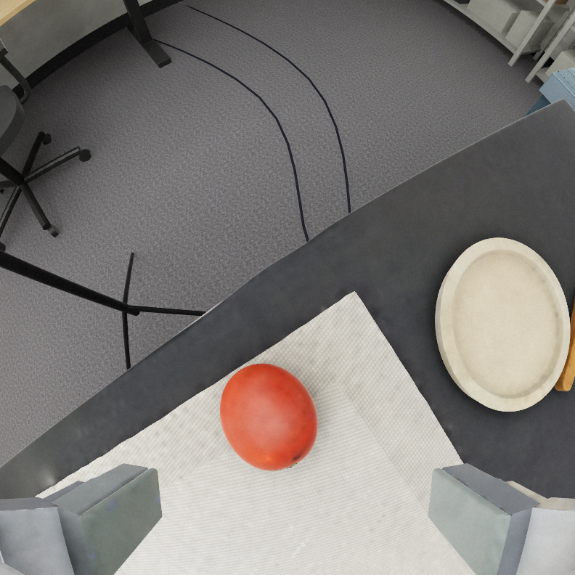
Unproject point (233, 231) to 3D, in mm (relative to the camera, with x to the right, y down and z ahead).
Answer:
(-186, -192, 1106)

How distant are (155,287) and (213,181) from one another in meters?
0.442

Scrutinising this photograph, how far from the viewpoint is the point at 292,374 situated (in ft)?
0.568

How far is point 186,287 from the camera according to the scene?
1.063 meters

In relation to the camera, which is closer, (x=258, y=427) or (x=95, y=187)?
(x=258, y=427)

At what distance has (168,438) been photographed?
0.193m

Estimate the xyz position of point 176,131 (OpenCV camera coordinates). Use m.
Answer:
(-0.466, -0.663, 1.219)

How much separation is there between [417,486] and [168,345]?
197mm

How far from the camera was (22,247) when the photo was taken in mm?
1119

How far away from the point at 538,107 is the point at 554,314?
0.411 metres

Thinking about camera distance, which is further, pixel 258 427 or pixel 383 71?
pixel 383 71

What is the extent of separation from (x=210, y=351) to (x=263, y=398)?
0.067 m

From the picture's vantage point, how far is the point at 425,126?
1218 millimetres

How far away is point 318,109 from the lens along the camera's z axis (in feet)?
4.045

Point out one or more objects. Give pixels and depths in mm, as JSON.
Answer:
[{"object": "beige round plate", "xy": [515, 359], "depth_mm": 195}, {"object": "knife", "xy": [570, 364], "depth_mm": 187}, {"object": "red tomato", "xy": [267, 428], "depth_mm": 148}]

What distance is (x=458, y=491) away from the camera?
0.059m

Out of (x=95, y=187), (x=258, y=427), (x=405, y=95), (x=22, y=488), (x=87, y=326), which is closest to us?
(x=258, y=427)

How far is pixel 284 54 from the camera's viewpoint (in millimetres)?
1329
